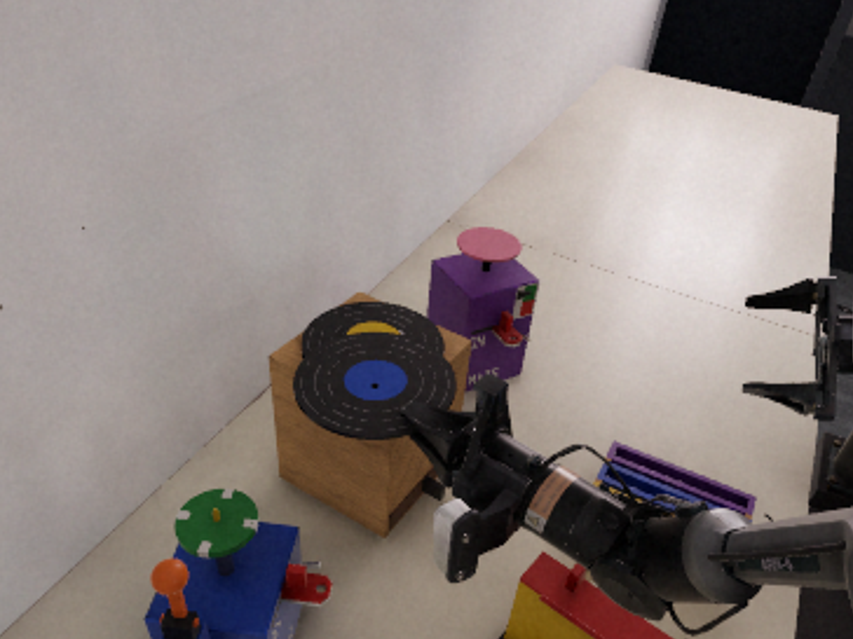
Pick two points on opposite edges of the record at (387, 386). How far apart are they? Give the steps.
Real span ≈ 14.9 cm
Opposite edges: (293, 386), (456, 386)
Span in pixels = 456 - 293 = 163 px
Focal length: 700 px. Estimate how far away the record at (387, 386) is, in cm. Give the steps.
Depth = focal length × real span / span in pixels = 700 × 14.9 / 163 = 64.0 cm
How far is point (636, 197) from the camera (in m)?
1.53
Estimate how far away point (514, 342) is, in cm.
90.5
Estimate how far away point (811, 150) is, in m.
1.84
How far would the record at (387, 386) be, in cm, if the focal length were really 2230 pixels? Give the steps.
Depth = focal length × real span / span in pixels = 2230 × 14.9 / 163 = 203.8 cm
